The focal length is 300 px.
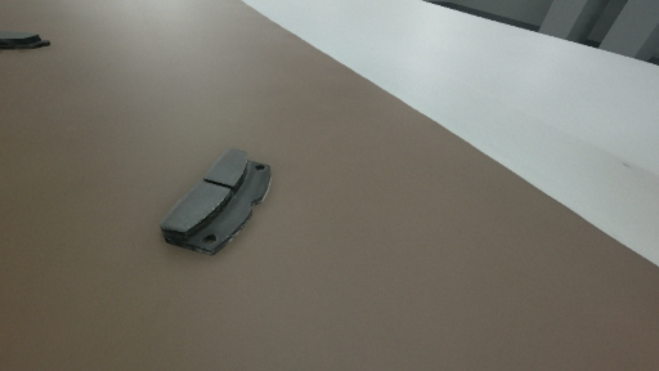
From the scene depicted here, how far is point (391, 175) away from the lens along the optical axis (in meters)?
0.249

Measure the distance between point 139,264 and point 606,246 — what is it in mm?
302

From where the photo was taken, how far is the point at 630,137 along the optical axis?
0.370 meters

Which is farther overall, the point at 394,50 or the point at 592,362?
the point at 394,50

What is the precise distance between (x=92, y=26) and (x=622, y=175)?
726 millimetres

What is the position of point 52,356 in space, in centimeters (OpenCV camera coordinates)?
(-11.5, 7.1, 12.6)

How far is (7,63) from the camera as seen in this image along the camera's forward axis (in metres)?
0.338

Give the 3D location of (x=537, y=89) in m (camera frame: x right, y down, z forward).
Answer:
(0.323, -0.149, 0.470)

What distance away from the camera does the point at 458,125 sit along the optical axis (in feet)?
1.110

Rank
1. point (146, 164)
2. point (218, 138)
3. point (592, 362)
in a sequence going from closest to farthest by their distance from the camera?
point (592, 362) < point (146, 164) < point (218, 138)

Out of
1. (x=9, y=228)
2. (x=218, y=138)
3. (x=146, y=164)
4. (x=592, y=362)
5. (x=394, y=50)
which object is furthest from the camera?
(x=394, y=50)

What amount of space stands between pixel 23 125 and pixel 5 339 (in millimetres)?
203

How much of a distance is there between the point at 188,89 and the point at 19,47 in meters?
0.234

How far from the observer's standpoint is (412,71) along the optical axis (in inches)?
18.62

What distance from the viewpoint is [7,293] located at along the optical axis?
0.144 metres

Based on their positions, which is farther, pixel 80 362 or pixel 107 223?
pixel 107 223

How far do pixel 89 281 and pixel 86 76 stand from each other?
0.289m

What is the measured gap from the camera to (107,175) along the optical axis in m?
0.214

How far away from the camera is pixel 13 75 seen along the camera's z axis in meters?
0.318

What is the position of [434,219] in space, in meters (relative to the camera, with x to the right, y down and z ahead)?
(0.074, 0.024, 0.214)

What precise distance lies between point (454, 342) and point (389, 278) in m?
0.044

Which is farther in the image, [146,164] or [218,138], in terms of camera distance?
[218,138]

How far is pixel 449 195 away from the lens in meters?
0.237
